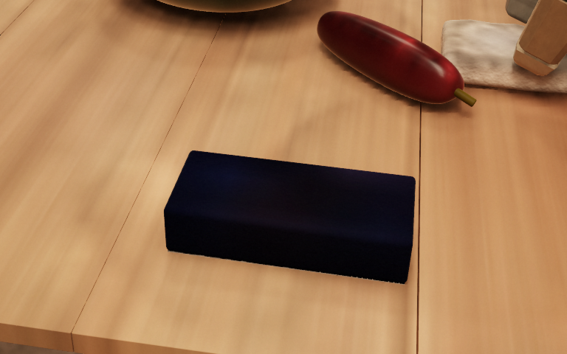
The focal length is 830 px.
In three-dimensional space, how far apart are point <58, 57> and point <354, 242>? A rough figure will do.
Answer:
About 30 centimetres apart.
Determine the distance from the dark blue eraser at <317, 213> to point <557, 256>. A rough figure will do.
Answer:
Around 13 centimetres, point to point.
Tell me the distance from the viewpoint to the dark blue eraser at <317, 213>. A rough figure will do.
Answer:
Roughly 42 centimetres.
